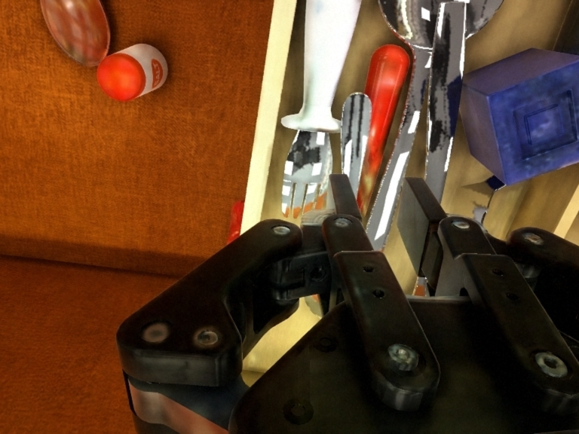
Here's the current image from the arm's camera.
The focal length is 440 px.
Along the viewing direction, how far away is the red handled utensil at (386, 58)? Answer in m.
Looks like 0.195 m.
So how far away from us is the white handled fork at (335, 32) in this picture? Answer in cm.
The white handled fork at (335, 32) sits about 18.8 cm away.
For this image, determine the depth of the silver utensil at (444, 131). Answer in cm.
Estimated at 20.2 cm.
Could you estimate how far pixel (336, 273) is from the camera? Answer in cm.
Approximately 10.5 cm.
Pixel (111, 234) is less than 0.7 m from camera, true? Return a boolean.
True
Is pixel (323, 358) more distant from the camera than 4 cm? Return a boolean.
True
